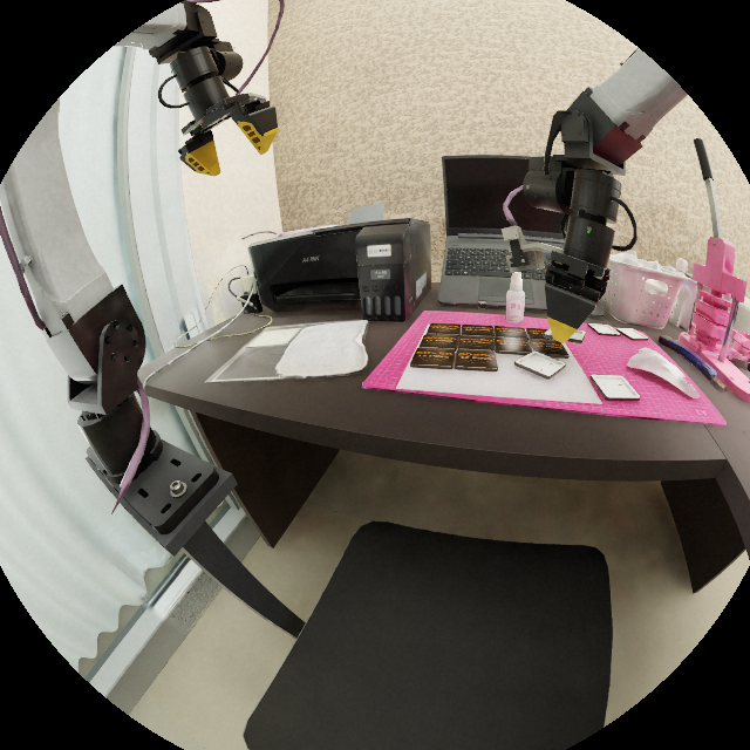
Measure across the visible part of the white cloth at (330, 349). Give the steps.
Actual size ≈ 12.2 cm
Endpoints: (282, 355), (364, 346)
Apparent size = √((364 - 282)² + (355 - 346)²) = 82 px
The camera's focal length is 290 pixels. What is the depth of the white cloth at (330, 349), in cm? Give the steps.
Depth = focal length · actual size / apparent size = 290 · 12.2 / 82 = 43.1 cm
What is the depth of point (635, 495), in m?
0.78
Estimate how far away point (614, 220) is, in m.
0.20
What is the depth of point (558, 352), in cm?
32.2
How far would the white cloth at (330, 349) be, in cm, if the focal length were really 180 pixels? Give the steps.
Depth = focal length · actual size / apparent size = 180 · 12.2 / 82 = 26.8 cm
